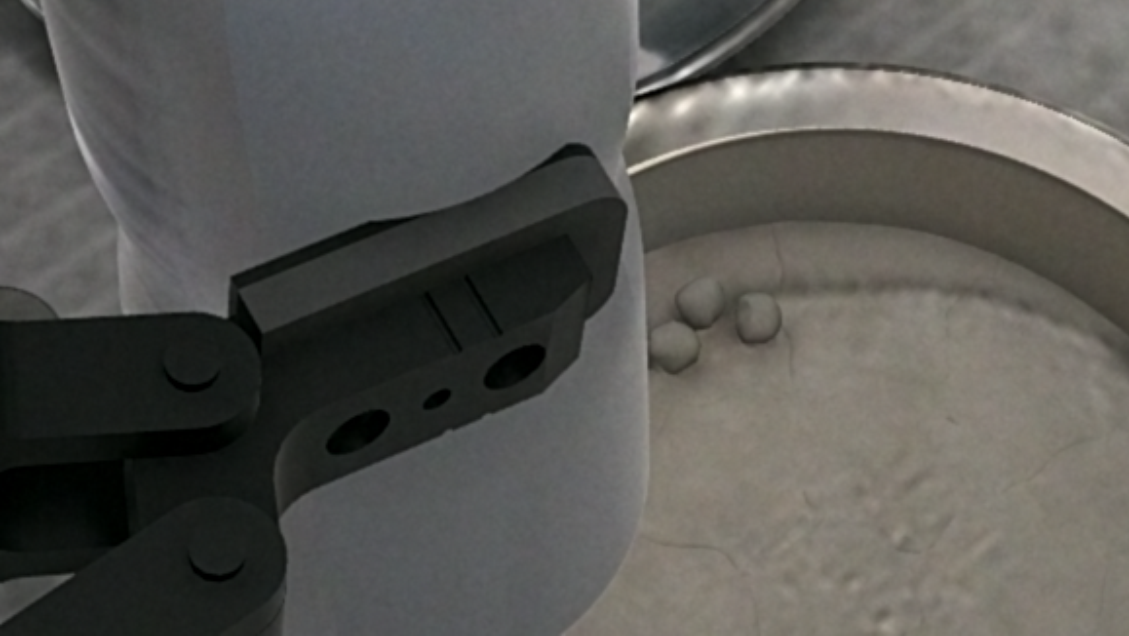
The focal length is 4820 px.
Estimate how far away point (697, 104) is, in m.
0.619
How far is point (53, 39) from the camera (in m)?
0.438
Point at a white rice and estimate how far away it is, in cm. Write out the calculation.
Pixel: (806, 599)
Edge pixels: (747, 576), (922, 576)
Size in pixels = 922 - 747 = 175 px
Real size ≈ 2.2 cm
Depth = focal length × real size / size in pixels = 4820 × 2.2 / 175 = 60.6 cm
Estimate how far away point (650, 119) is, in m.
0.618
